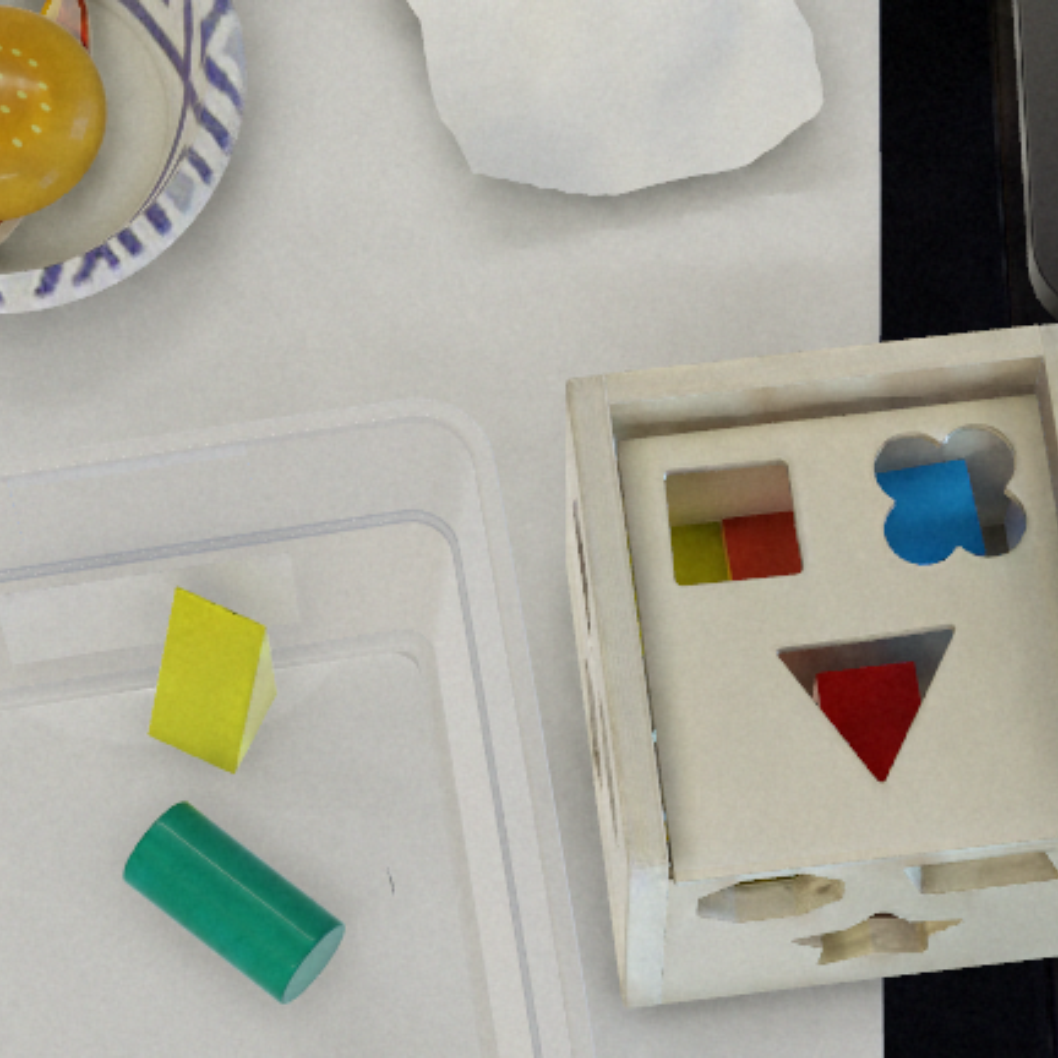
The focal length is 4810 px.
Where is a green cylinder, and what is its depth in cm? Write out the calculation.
Location: (265, 909)
Edges: (144, 832), (322, 971)
Size in the image = √((322 - 144)² + (971 - 832)²) = 226 px
Physical size ≈ 6.5 cm
Distance from the camera = focal length · physical size / size in the image = 4810 · 6.5 / 226 = 138.3 cm
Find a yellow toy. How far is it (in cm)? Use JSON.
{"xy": [206, 691], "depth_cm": 139.2}
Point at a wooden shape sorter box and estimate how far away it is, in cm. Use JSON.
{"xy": [1024, 843], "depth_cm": 127.9}
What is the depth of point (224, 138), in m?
1.45
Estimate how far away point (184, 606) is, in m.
1.37
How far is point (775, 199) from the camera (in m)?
1.49
